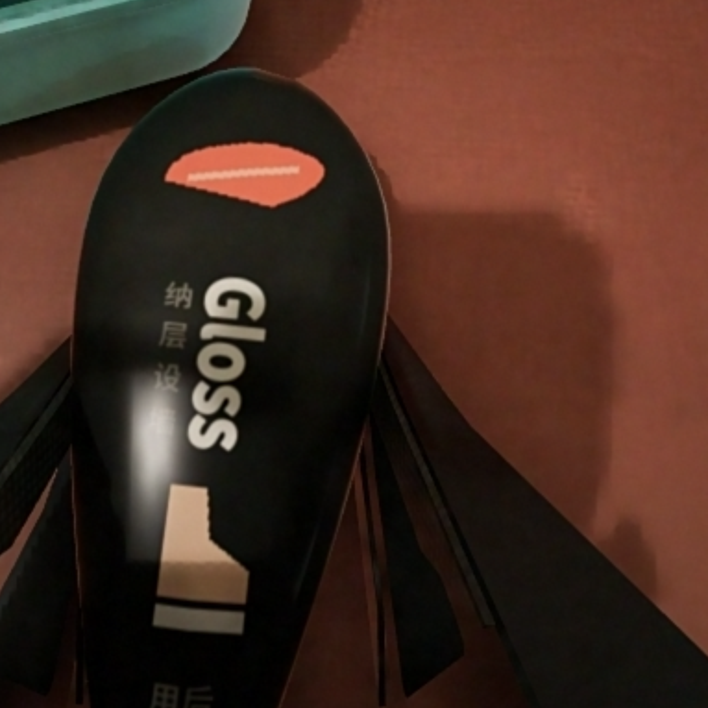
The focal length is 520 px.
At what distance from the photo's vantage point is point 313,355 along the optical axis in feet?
0.256

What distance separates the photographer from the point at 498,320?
0.390 ft

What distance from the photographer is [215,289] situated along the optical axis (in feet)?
0.245

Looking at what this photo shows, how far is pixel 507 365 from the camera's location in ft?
0.392

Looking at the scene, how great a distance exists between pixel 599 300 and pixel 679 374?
0.072 feet

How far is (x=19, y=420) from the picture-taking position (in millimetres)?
66

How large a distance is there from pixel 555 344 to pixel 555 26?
75 millimetres

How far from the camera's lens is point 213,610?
0.076 m

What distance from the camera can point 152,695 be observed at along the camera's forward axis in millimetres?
75

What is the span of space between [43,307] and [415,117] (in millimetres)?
93

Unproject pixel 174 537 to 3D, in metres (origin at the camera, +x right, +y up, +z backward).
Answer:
(-0.025, -0.025, -0.075)

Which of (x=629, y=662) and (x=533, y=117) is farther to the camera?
(x=533, y=117)

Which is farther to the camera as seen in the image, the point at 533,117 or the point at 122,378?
the point at 533,117

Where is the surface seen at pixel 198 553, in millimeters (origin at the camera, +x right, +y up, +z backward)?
(-22, -27, -75)

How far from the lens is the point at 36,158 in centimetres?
10.1

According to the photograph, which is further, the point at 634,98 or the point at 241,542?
the point at 634,98

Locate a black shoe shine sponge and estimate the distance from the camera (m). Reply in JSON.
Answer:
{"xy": [213, 603], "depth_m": 0.076}

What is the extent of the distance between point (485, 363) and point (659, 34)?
0.293ft
